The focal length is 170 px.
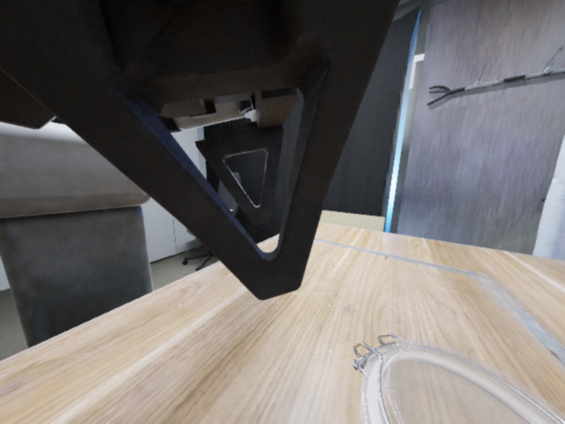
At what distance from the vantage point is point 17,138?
0.218 metres

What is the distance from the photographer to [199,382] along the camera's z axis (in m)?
0.149

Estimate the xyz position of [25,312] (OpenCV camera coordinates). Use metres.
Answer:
(-0.388, 0.151, 0.260)

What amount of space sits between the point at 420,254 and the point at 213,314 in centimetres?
47.3

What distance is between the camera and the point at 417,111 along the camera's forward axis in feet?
4.628

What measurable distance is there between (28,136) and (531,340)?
0.663 m

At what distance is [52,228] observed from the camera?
26.8 centimetres

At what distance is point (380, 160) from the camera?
1554 mm

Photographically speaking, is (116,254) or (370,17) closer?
(370,17)

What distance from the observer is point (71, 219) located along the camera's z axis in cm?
28.3

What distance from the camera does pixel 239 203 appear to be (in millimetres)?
139

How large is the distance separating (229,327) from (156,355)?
71 millimetres

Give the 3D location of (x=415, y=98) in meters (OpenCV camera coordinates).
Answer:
(1.079, -0.921, 1.401)

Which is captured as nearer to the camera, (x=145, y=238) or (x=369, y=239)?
(x=145, y=238)

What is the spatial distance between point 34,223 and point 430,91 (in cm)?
207.4

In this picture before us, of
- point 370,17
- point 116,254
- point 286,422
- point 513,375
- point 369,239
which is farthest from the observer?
point 369,239

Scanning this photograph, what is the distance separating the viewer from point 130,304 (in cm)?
23.9

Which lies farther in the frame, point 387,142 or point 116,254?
point 387,142

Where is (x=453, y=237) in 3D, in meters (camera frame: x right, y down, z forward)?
(1.395, 0.205, 1.408)

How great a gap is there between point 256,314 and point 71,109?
0.821 ft

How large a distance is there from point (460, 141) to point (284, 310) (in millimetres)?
1845

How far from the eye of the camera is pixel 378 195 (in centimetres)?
160.1

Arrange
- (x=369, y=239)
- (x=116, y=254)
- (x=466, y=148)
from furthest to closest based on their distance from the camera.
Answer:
(x=466, y=148), (x=369, y=239), (x=116, y=254)
